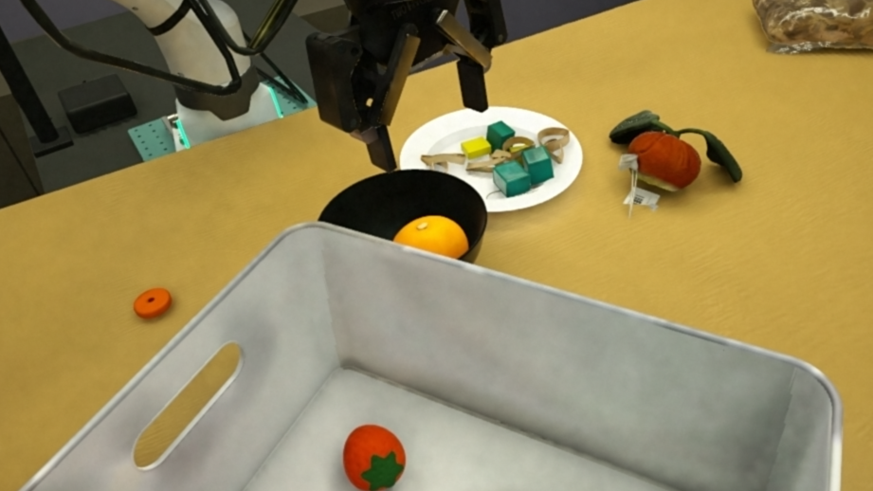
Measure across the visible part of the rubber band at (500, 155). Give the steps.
True span: about 7.9 cm
Opposite edges: (474, 171), (529, 139)
Span in the image = sqrt((529 - 474)^2 + (171 - 139)^2) = 64 px
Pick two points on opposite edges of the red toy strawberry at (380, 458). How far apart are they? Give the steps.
True span: about 4.6 cm
Opposite edges: (343, 458), (405, 458)
Span in the image = 405 - 343 = 62 px
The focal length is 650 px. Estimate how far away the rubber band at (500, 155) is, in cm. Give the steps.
Distance = focal length * true span / span in the image = 650 * 7.9 / 64 = 80.2 cm
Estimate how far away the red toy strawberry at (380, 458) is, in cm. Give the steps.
Distance = focal length * true span / span in the image = 650 * 4.6 / 62 = 48.2 cm
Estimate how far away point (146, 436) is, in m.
0.548
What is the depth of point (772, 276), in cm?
63.3
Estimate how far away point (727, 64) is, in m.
0.975
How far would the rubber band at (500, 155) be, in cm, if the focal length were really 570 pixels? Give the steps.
Distance = focal length * true span / span in the image = 570 * 7.9 / 64 = 70.4 cm
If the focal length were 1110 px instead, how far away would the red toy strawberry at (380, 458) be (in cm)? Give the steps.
Distance = focal length * true span / span in the image = 1110 * 4.6 / 62 = 82.4 cm
